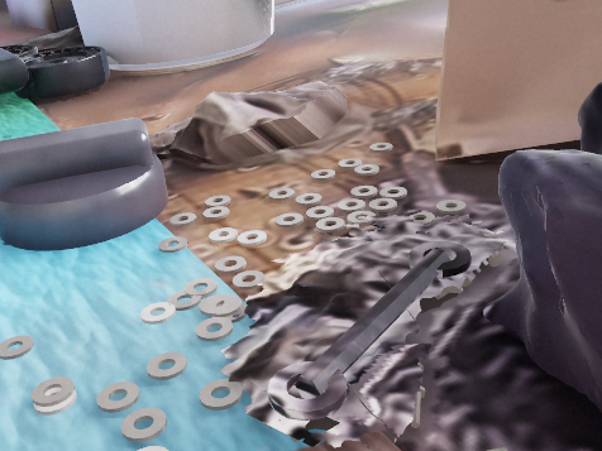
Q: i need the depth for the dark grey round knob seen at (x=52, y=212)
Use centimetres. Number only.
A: 22.2
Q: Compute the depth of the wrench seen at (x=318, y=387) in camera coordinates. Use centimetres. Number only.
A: 13.0
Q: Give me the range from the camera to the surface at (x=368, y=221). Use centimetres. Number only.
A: 22.5
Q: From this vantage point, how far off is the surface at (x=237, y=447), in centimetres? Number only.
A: 13.6
